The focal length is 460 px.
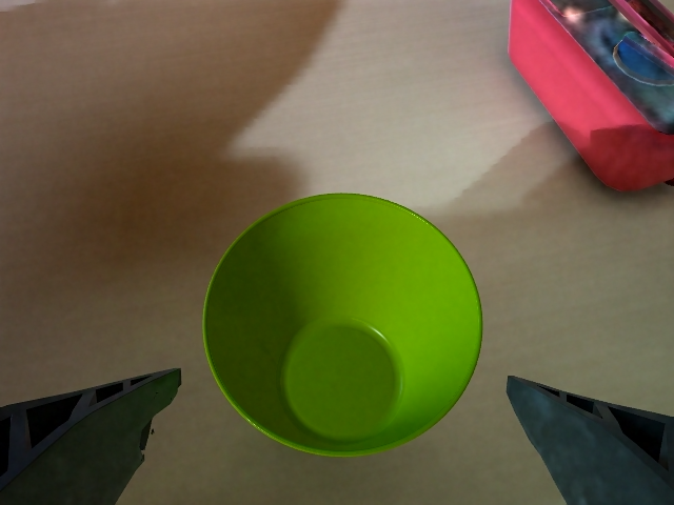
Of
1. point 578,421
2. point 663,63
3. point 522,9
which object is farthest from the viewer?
point 522,9

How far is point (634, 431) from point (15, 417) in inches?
4.25

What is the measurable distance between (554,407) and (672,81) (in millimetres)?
203

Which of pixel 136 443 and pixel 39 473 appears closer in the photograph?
pixel 39 473

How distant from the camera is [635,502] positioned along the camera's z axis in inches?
2.73

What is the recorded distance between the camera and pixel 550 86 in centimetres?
25.5

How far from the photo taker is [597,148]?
235 mm

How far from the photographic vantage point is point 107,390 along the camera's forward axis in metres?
0.096

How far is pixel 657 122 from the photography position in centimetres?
20.9

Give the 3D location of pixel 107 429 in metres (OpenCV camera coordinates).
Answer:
(-0.041, 0.032, 0.084)

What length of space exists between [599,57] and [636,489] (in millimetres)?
225

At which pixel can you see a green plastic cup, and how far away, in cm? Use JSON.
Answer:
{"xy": [383, 339], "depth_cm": 20.6}

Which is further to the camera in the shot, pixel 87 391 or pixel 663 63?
pixel 663 63

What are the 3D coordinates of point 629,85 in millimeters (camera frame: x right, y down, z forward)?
(138, -79, 220)

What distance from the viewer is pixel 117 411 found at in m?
0.087

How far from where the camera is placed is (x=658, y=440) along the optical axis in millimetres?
80

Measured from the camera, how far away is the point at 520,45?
0.880 feet

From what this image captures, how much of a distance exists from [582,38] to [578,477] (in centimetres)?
22.9
